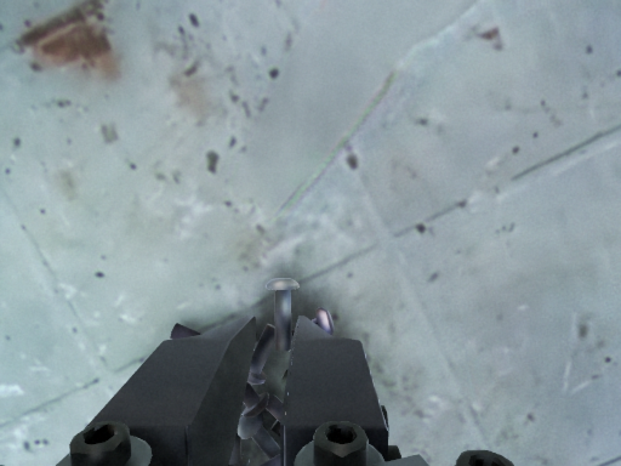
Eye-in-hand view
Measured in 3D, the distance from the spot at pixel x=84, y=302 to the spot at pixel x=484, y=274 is 120 mm.
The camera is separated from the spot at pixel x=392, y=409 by 126 mm.
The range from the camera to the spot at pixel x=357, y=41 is 111 mm.
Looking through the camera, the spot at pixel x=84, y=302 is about 121 mm away.
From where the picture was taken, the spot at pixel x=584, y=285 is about 120 mm away.
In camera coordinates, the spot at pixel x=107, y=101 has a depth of 113 mm.
